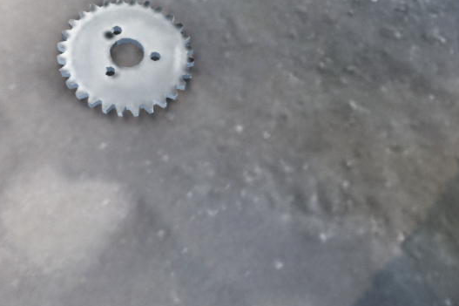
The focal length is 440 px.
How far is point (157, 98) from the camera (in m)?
0.20
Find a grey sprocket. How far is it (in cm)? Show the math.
Location: (153, 83)
Opposite edges: (58, 43), (188, 69)
Span in the image = √((188 - 58)² + (69 - 43)²) = 133 px
True span ≈ 6.1 cm
Depth = focal length · true span / span in the image = 440 · 6.1 / 133 = 20.2 cm
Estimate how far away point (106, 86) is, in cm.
19.8
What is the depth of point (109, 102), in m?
0.20
